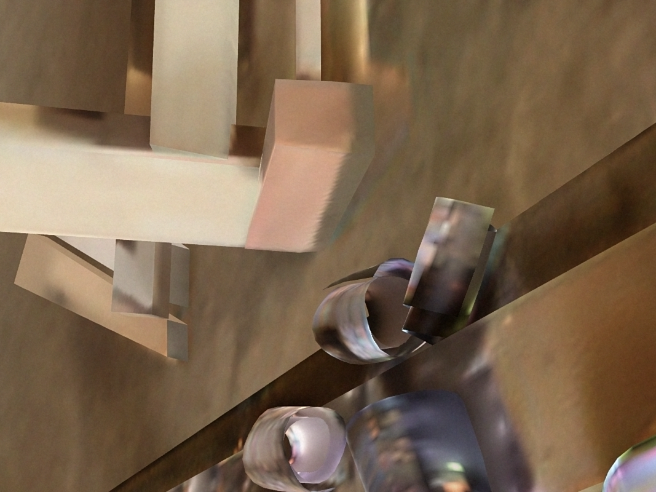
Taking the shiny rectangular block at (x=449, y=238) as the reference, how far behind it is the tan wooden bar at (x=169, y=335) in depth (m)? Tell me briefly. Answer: Just about 1.7 m.
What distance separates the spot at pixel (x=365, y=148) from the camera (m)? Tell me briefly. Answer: 1.7 m.
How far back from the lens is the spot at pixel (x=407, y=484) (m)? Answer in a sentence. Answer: Its depth is about 0.4 m.
